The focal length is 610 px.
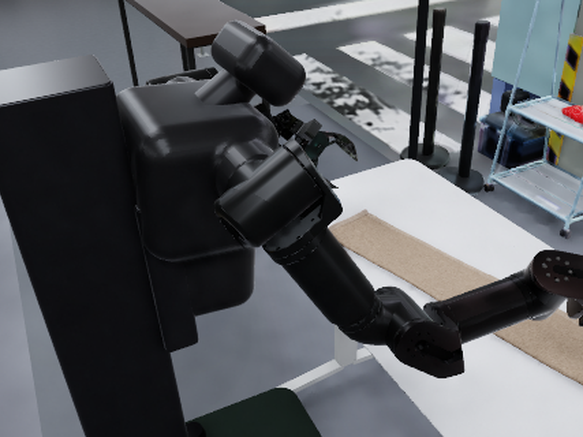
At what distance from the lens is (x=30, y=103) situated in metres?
0.778

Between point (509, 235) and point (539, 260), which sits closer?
point (539, 260)

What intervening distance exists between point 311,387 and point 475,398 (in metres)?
1.136

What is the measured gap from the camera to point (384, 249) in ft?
5.192

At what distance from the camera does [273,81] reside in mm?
907

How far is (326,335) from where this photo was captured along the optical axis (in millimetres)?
2473

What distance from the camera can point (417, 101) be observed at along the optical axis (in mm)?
3207

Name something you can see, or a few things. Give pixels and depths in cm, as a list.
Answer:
- long brown towel [443,268]: 150.6 cm
- rack [549,186]: 324.6 cm
- post [433,93]: 350.9 cm

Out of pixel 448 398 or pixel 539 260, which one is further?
pixel 448 398

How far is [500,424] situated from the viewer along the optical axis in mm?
1126

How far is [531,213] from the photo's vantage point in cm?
318.5

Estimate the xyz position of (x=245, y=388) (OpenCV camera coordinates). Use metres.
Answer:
(-0.171, 0.624, 2.249)

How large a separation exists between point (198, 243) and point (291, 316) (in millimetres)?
1700

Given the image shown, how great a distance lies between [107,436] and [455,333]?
652 mm

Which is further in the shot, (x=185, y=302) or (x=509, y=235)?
(x=509, y=235)

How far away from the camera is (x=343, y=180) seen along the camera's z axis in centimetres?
190.4

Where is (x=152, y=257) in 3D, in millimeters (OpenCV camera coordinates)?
(-215, 60, 944)

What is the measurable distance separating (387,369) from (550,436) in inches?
12.49
